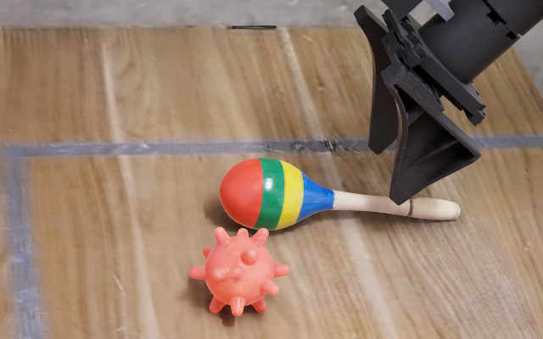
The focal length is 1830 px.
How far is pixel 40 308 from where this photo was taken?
1.332 m

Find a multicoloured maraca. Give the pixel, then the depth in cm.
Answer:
(281, 200), 141.2 cm

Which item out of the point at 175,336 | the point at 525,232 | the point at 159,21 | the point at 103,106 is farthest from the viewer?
the point at 159,21

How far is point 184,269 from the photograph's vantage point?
1.389 m

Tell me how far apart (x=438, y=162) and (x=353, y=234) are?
0.099 meters

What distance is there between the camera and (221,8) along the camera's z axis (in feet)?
5.727

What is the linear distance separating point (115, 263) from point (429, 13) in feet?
1.735

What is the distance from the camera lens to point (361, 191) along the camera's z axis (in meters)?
1.507

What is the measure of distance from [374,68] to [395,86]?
110 millimetres

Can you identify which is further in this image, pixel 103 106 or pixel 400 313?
pixel 103 106

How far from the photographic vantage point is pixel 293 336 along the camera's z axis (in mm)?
1327

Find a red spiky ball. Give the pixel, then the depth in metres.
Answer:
(235,259), 1.314 metres

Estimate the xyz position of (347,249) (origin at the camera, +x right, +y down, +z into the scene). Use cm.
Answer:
(5.9, 6.3, 143.1)

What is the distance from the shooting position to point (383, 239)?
144.8cm

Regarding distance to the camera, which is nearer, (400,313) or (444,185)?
(400,313)

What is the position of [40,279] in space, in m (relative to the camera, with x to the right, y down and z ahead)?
(-0.172, 0.082, 1.363)

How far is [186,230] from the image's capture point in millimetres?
1436

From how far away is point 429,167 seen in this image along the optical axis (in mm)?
1401
